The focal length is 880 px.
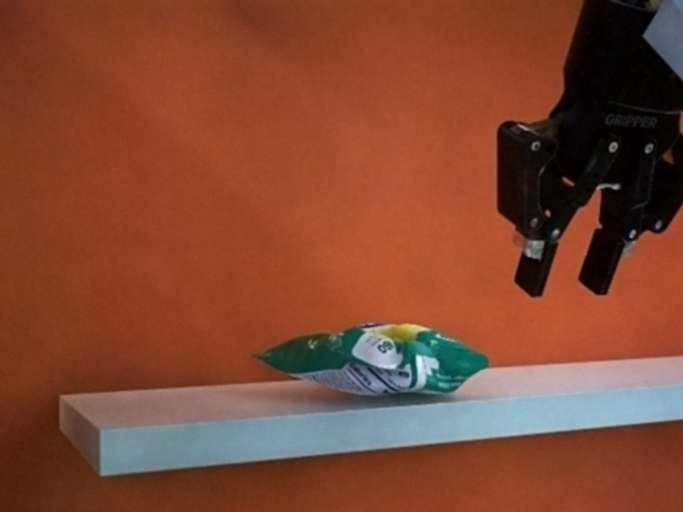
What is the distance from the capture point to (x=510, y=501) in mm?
859

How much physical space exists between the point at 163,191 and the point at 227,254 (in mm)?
75

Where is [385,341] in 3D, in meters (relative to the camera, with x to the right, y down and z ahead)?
(0.030, 0.058, 0.595)

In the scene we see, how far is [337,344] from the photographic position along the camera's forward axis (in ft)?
1.978

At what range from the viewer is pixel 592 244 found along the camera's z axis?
0.555 m

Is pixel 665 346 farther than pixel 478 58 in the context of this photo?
Yes

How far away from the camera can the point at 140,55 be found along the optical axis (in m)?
0.707

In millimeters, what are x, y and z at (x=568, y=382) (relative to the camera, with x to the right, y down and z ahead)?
(180, 100, 710)

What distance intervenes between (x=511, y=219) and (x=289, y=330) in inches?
12.07

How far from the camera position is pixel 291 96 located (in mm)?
761

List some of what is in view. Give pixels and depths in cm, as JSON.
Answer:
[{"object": "green chip packet", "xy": [452, 364], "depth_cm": 61.9}]

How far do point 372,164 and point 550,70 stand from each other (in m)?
0.217

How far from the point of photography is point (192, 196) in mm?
727

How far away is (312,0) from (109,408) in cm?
39.1

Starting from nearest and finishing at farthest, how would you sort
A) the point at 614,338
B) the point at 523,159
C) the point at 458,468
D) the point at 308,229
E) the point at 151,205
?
the point at 523,159 → the point at 151,205 → the point at 308,229 → the point at 458,468 → the point at 614,338

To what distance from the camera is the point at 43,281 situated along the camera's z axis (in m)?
0.679

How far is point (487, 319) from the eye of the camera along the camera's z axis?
33.30 inches

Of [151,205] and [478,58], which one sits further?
[478,58]
